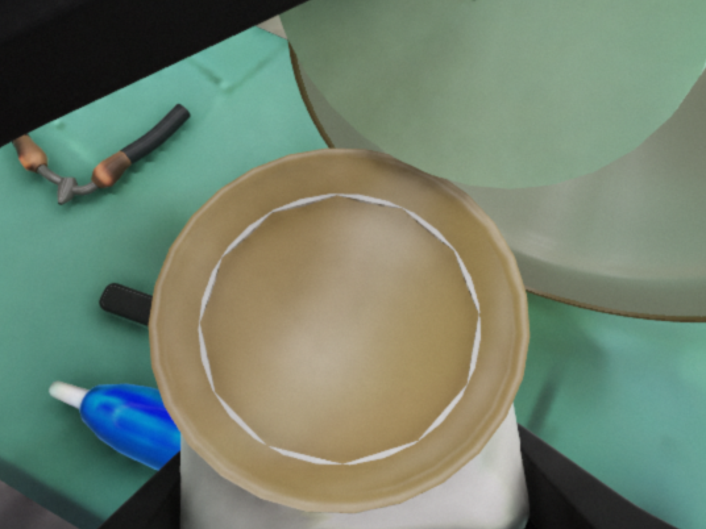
[INFO] the spot at 640,453 range from camera: 247mm.
[INFO] excess range of the spot at 138,290 relative to the spot at 588,41: 213mm.
[INFO] depth of the black stick brush at 133,307: 260mm.
[INFO] distance from the black stick brush at 133,307 to the spot at 138,290: 14mm.
[INFO] measured depth of the spot at 497,3: 60mm.
[INFO] d(the spot at 269,157, the spot at 497,3): 242mm.
